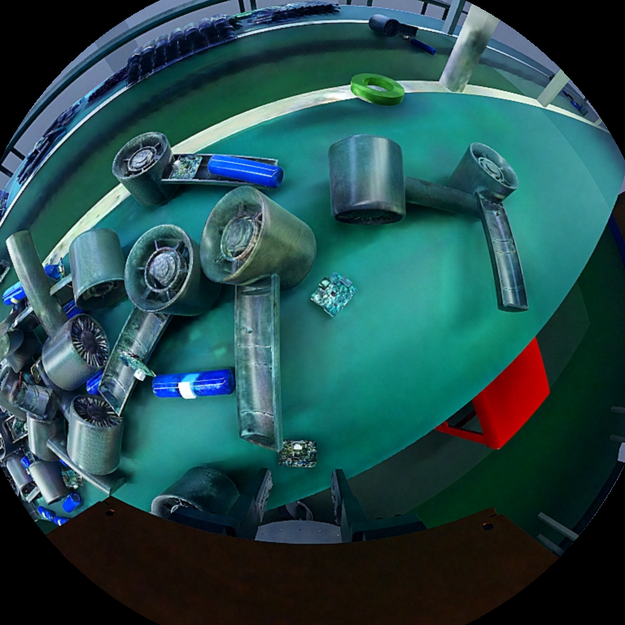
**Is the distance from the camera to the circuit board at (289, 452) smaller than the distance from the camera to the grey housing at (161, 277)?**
No.

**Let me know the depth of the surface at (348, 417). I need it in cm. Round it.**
16 centimetres.

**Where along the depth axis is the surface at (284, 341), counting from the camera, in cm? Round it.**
16 centimetres.

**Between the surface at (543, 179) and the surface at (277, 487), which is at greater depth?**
The surface at (543, 179).

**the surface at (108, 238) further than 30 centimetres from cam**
No.

